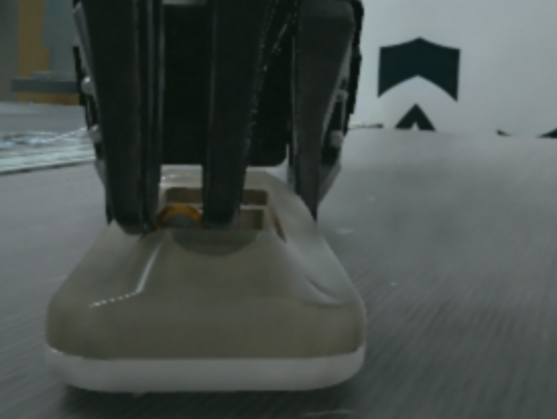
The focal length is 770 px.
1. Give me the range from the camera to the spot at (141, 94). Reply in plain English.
The estimated depth of the spot at (141, 94) from the camera is 12.1 cm.
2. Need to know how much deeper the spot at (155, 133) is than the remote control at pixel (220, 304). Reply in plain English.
Subtracting the depth of the remote control at pixel (220, 304) from that of the spot at (155, 133) gives 2.2 cm.
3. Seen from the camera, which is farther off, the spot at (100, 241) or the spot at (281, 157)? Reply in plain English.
As for the spot at (100, 241) and the spot at (281, 157), the farther away is the spot at (281, 157).
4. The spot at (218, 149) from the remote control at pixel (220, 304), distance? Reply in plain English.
Measured point to point, the spot at (218, 149) and the remote control at pixel (220, 304) are 2.4 cm apart.
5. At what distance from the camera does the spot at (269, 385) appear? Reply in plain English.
The camera is separated from the spot at (269, 385) by 11.7 cm.
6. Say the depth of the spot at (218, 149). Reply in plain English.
In camera coordinates, the spot at (218, 149) has a depth of 12.2 cm.
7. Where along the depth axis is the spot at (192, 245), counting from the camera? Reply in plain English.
The range from the camera to the spot at (192, 245) is 12.7 cm.
